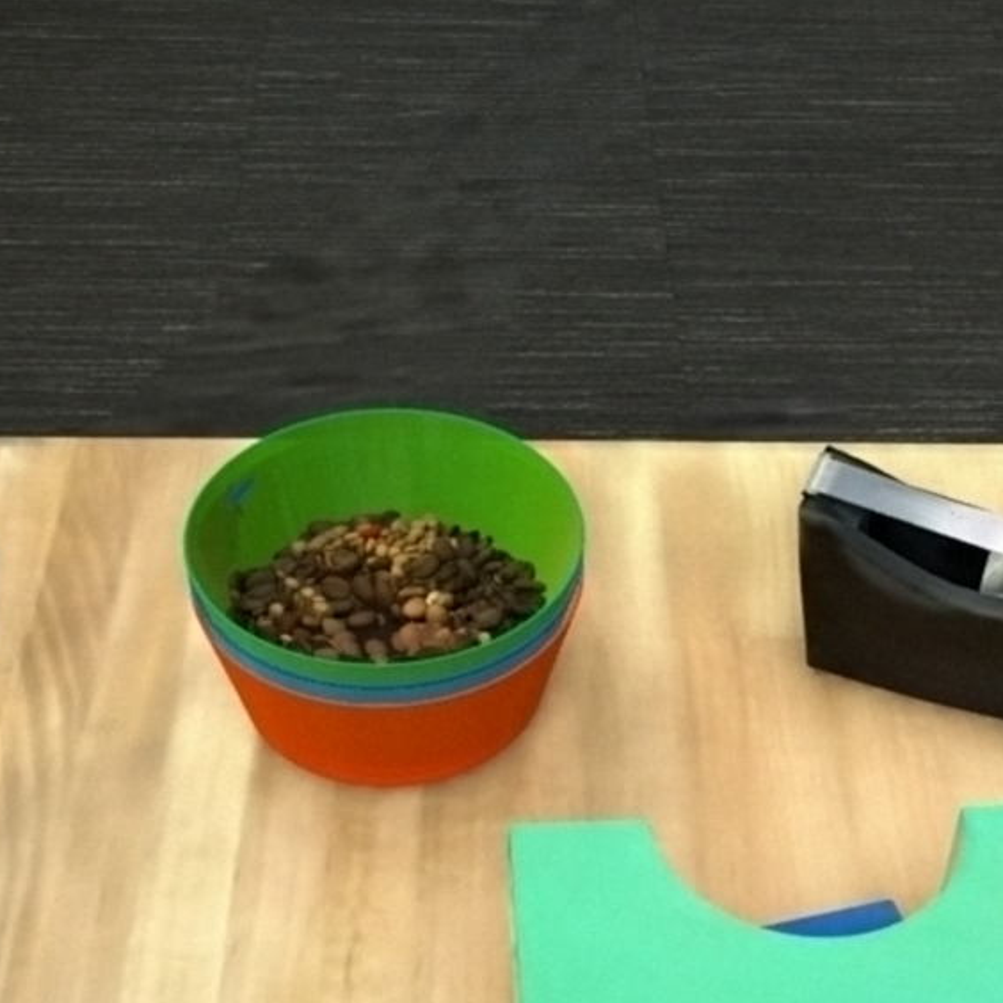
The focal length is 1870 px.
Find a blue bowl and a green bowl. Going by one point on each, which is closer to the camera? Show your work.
Blue bowl: at (262, 671), depth ≈ 53.2 cm
Green bowl: at (461, 452), depth ≈ 60.6 cm
Comparison: 53.2 < 60.6
Closer: blue bowl
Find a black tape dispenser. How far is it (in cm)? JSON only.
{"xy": [898, 559], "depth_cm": 57.7}
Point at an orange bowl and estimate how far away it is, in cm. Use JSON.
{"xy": [472, 740], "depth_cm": 55.7}
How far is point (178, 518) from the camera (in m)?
0.659
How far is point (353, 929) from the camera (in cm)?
53.1
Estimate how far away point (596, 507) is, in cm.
67.3
